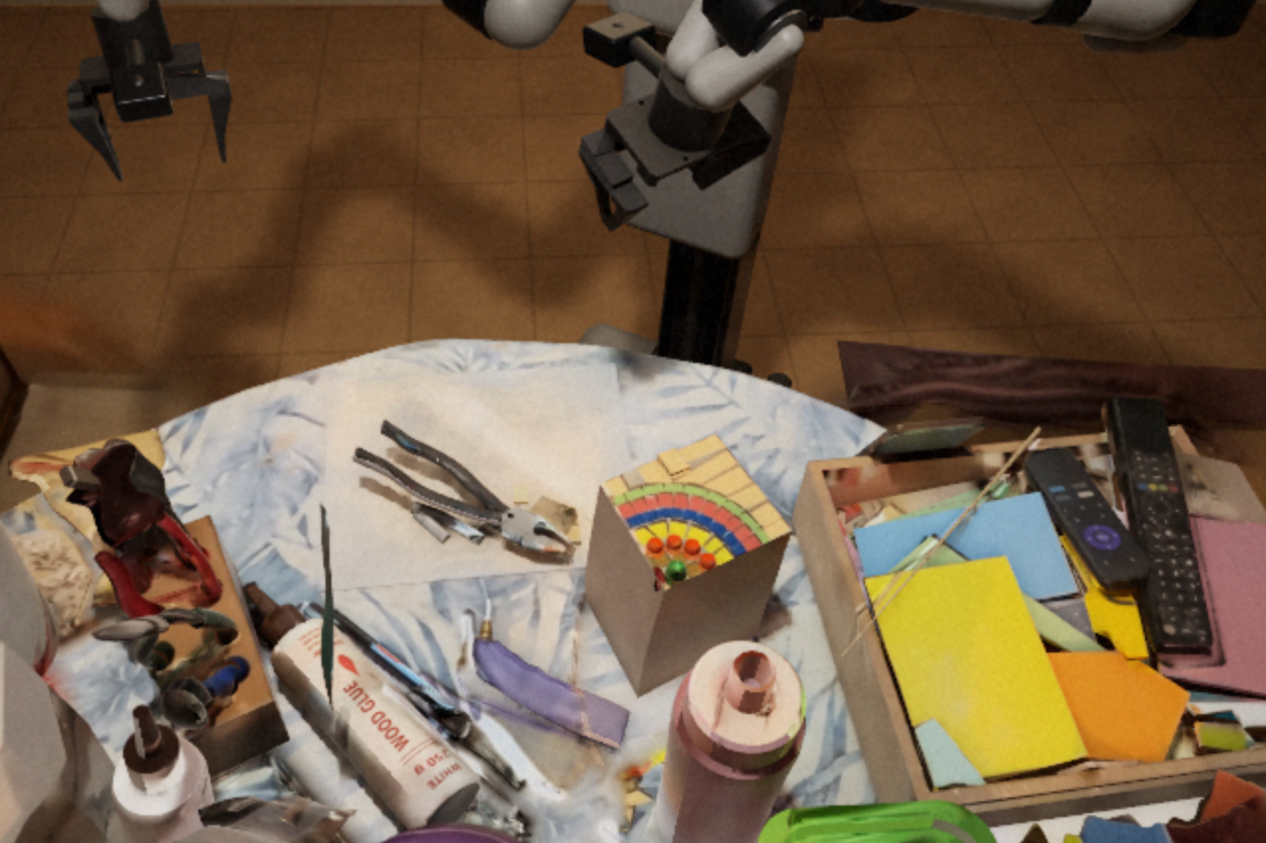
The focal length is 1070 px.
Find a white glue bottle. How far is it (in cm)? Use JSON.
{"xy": [395, 764], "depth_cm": 75.6}
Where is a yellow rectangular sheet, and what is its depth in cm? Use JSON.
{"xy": [949, 625], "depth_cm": 80.0}
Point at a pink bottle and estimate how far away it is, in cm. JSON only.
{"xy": [715, 830], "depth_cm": 69.4}
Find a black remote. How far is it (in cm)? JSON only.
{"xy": [1173, 574], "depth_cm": 81.4}
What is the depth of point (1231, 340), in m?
2.16
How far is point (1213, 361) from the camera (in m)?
2.12
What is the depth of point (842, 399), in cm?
204.4
